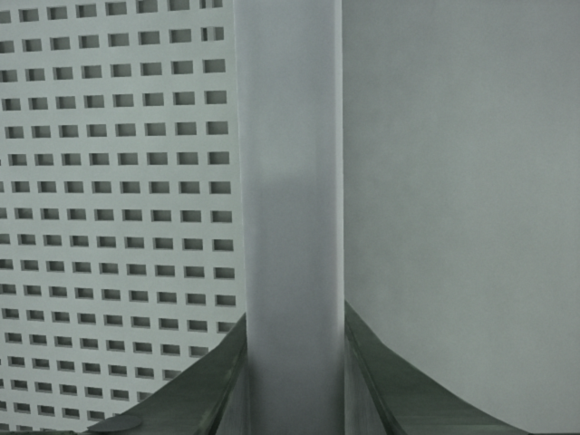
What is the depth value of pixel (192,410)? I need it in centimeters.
8 cm

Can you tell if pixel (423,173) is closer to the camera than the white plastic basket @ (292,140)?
no

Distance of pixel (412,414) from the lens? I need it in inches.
3 in

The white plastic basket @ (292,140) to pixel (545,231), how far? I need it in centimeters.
13 cm

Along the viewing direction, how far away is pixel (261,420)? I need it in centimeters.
10 cm

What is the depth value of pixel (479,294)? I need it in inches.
8 in

